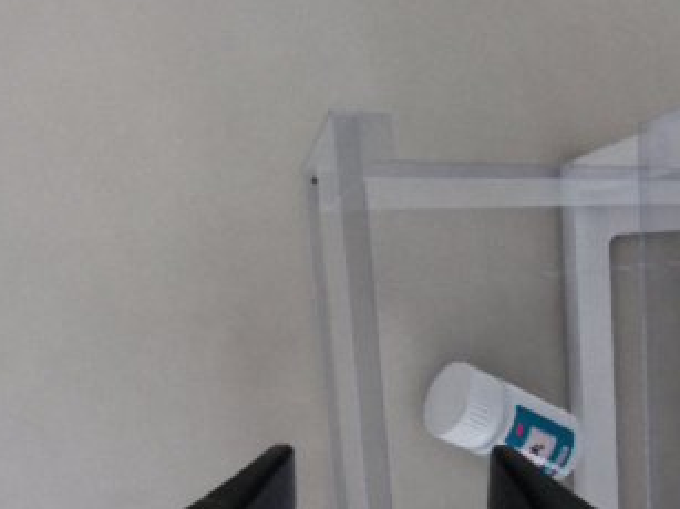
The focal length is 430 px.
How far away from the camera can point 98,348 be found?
7.39 inches

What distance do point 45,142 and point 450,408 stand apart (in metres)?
0.19

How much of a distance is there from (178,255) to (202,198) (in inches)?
1.06

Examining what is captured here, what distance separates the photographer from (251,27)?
0.700 ft

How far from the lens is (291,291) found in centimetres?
20.5

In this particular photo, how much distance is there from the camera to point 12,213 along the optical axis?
187 mm

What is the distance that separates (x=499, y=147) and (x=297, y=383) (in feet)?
0.54

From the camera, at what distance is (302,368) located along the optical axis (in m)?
0.20

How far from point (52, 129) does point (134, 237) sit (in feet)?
0.16

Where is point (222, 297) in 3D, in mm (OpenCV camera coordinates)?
(-49, 23, 199)

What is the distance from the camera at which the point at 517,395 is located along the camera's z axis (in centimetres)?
17.8

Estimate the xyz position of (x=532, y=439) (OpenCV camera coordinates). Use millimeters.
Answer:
(87, 84, 170)

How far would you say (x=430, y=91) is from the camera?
22.9 cm

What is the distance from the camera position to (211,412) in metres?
0.19

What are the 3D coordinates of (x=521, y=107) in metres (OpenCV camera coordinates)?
(0.104, -0.078, 0.240)

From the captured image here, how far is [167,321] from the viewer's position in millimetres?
194

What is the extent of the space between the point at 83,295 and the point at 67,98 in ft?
0.25
